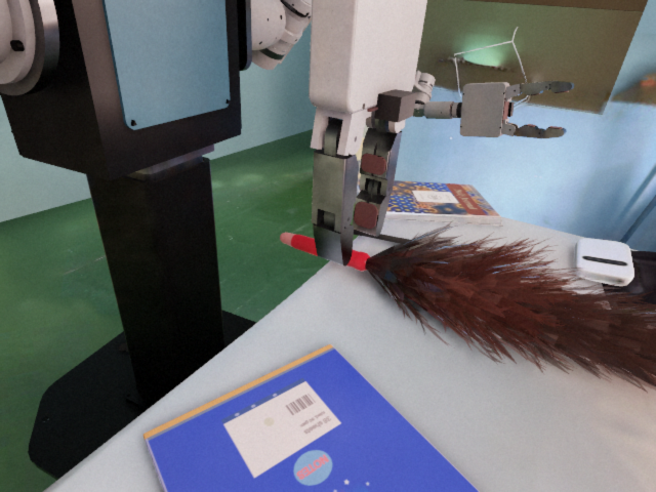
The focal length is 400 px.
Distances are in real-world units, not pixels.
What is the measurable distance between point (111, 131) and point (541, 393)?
53.0 cm

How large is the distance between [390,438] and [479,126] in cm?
114.6

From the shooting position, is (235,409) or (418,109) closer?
(235,409)

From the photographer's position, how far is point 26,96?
487 mm

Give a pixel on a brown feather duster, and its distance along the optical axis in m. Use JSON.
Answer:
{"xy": [465, 293], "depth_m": 0.393}

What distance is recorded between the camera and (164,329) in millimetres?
710

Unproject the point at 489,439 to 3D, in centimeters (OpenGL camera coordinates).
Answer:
(12.1, -14.5, -30.0)

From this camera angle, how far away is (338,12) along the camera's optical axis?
29.8cm

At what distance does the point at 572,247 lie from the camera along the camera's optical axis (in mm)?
583

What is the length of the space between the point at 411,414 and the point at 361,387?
4.4 centimetres

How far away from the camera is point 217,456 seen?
266 mm

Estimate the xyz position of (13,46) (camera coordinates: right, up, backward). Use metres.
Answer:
(-0.301, 0.191, -0.383)

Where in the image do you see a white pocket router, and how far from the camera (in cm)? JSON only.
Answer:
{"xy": [598, 255], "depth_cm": 53.2}

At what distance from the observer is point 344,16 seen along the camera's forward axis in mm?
297

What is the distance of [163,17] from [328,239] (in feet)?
1.168

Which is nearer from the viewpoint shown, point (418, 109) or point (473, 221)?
point (473, 221)

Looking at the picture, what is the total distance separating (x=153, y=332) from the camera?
0.729 m

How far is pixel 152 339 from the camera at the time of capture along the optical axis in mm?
741

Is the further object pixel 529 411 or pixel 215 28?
pixel 215 28
